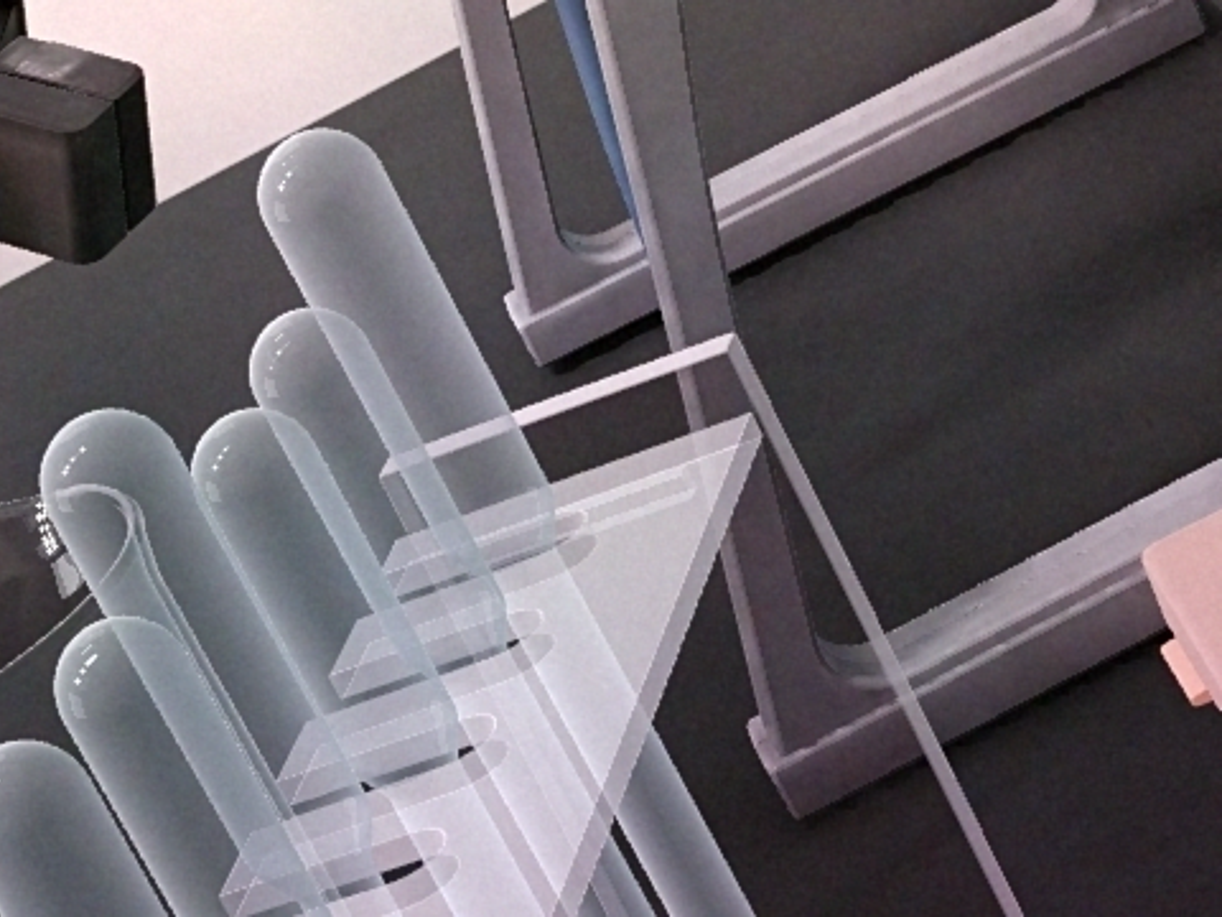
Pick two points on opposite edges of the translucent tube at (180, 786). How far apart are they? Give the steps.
Physical size ≈ 1.3 cm
Opposite edges: (122, 819), (241, 753)
Apparent size = √((241 − 122)² + (819 − 753)²) = 136 px
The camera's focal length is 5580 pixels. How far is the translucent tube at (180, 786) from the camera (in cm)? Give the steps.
Distance = focal length × physical size / apparent size = 5580 × 1.3 / 136 = 53.3 cm
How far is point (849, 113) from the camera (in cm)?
124.4
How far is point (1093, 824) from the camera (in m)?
0.917
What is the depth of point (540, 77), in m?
1.446
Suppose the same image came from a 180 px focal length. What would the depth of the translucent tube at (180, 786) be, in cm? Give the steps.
Distance = focal length × physical size / apparent size = 180 × 1.3 / 136 = 1.7 cm
